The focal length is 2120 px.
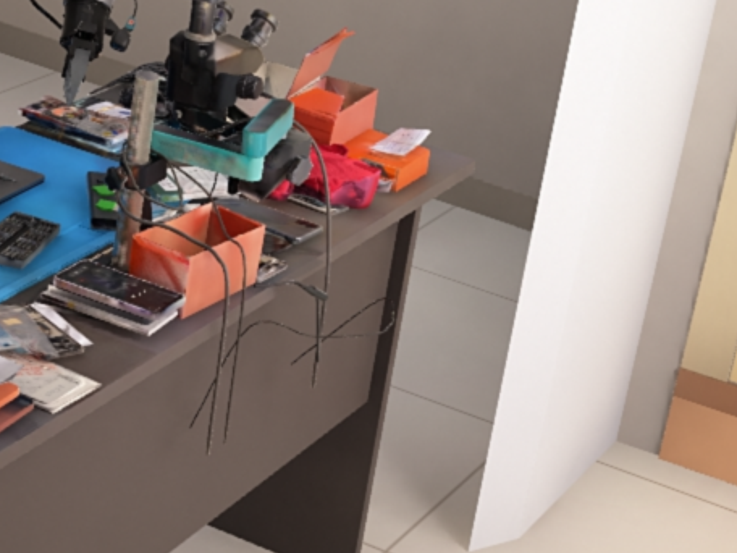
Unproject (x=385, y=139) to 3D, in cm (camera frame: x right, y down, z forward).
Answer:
(2.8, -22.4, 348.2)

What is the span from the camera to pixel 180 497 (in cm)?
306.6

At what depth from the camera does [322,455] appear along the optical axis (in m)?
3.720

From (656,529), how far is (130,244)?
5.236 ft

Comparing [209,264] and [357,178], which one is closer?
[209,264]

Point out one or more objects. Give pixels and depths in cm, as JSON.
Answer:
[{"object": "orange box", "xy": [336, 122], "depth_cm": 340.1}, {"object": "smartphone", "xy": [99, 290], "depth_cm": 279.1}]

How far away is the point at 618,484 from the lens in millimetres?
4279

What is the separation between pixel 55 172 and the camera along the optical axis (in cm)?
324.9

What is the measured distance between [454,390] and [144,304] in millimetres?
1854

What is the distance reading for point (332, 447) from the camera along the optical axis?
3705 mm

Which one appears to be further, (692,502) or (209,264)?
(692,502)

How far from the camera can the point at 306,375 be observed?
3.353 metres

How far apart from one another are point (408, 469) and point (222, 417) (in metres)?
1.137

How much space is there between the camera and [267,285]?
297.7 cm

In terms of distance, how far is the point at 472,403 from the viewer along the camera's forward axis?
4508 millimetres

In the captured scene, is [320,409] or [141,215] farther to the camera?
[320,409]

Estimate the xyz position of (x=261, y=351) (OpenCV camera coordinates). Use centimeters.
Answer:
(-16.0, 11.2, 316.4)

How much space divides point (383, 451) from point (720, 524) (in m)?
0.674
